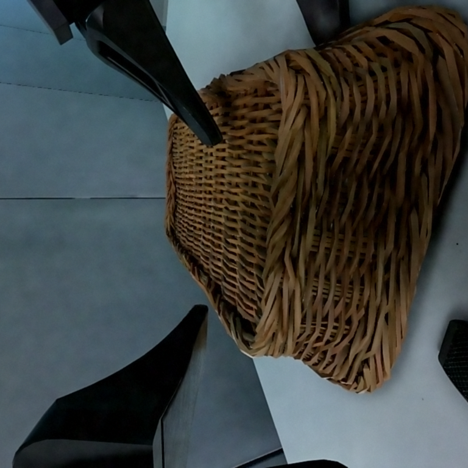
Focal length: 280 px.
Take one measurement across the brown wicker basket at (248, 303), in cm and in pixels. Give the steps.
True size ≈ 16.9 cm
Opposite edges: (250, 357), (343, 31)
Size in pixels = √((343 − 250)² + (357 − 31)²) = 339 px
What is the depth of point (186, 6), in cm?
46.1
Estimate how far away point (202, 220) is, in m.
0.227
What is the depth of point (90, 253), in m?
0.399
